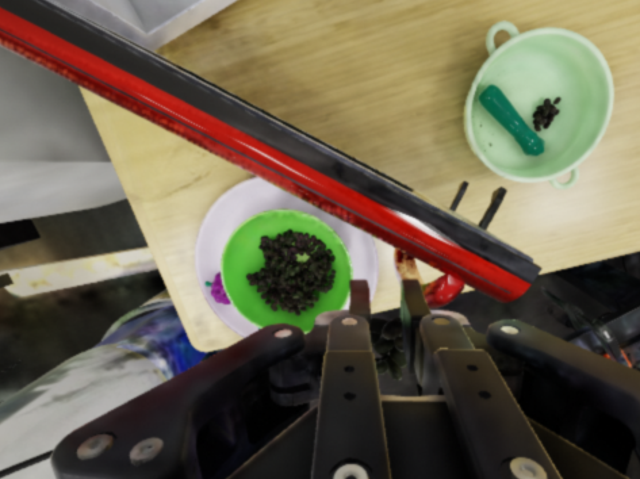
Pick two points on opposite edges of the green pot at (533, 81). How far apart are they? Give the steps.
Physical size ≈ 15.7 cm
Opposite edges: (472, 83), (607, 126)
Apparent size = √((607 - 472)² + (126 - 83)²) = 142 px
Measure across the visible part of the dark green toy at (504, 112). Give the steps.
Physical size ≈ 10.4 cm
Opposite edges: (483, 89), (541, 154)
Apparent size = √((541 - 483)² + (154 - 89)²) = 87 px
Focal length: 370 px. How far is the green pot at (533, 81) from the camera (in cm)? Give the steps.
Distance from the camera = focal length · physical size / apparent size = 370 · 15.7 / 142 = 40.9 cm
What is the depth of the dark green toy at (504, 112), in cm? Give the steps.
Distance from the camera = focal length · physical size / apparent size = 370 · 10.4 / 87 = 44.2 cm
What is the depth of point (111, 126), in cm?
46.8
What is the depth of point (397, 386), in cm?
151.2
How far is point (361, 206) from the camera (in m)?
0.189
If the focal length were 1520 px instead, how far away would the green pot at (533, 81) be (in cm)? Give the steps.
Distance from the camera = focal length · physical size / apparent size = 1520 · 15.7 / 142 = 168.1 cm
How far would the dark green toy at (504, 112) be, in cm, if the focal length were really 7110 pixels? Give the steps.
Distance from the camera = focal length · physical size / apparent size = 7110 · 10.4 / 87 = 849.9 cm
